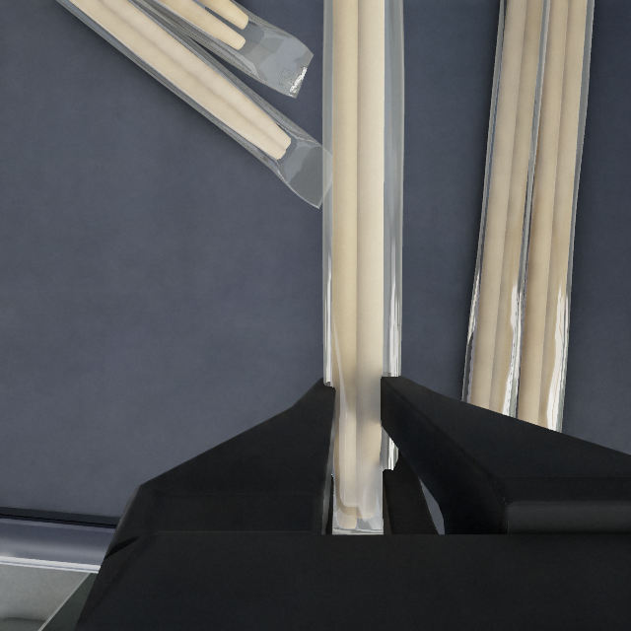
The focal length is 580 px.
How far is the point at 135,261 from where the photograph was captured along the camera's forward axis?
0.564 feet

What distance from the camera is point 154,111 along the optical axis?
0.560ft

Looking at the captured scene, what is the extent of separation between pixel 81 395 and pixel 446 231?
0.392 ft

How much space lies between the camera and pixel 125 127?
0.561 feet

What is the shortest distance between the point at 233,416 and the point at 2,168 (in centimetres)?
10.1

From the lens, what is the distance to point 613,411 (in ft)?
0.562

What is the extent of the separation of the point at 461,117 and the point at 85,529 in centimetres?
16.6

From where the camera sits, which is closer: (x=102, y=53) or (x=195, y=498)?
(x=195, y=498)

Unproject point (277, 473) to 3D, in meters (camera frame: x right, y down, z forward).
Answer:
(-0.004, 0.017, 0.061)

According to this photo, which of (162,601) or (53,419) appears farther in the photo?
(53,419)

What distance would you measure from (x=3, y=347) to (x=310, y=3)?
0.137 meters

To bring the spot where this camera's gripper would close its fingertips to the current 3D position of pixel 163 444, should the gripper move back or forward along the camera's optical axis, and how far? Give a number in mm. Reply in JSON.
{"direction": "forward", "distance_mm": 43}

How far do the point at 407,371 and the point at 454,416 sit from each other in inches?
3.75

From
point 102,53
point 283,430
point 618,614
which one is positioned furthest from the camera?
point 102,53

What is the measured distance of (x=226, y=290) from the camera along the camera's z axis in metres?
0.172

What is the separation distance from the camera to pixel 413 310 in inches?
6.74

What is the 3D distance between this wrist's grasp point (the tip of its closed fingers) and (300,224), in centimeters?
6.3

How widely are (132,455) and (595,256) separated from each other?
5.91 inches

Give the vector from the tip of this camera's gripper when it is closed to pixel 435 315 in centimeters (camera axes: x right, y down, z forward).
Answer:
(2.7, -1.9, 4.1)

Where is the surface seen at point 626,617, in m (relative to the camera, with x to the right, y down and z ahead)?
(0.024, 0.024, 0.045)

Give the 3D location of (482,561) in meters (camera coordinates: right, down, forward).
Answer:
(0.014, 0.021, 0.048)

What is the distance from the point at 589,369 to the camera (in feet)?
0.561

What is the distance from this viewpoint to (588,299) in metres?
0.171

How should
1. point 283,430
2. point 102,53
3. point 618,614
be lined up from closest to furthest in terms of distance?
point 618,614, point 283,430, point 102,53

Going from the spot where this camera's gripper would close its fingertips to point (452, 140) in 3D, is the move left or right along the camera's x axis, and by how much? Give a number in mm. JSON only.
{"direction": "right", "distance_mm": 32}

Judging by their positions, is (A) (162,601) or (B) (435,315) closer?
(A) (162,601)

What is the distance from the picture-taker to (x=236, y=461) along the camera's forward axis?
0.065 meters
